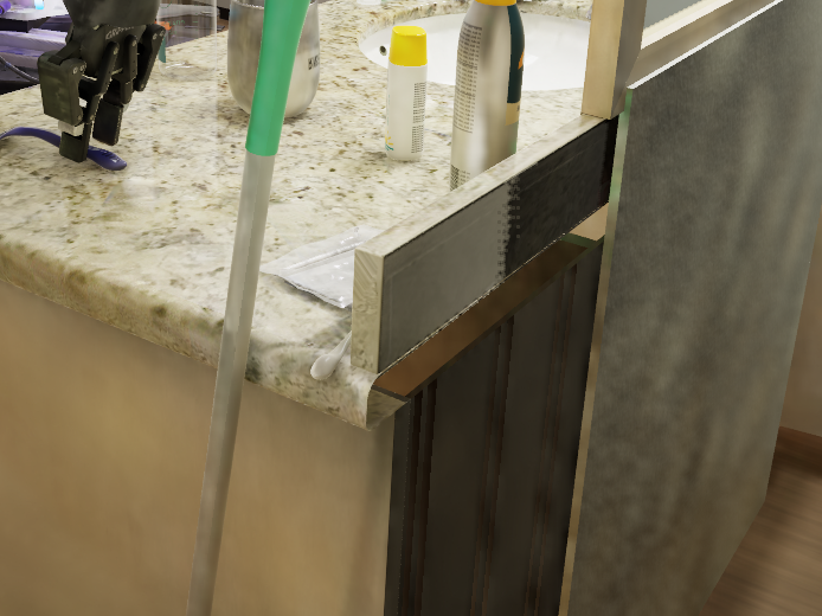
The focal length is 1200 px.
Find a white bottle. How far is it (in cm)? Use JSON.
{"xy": [406, 92], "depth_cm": 102.8}
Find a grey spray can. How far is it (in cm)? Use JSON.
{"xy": [487, 47], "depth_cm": 90.4}
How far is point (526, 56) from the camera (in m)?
1.665
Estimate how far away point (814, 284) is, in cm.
209.0
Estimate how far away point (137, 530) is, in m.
0.923
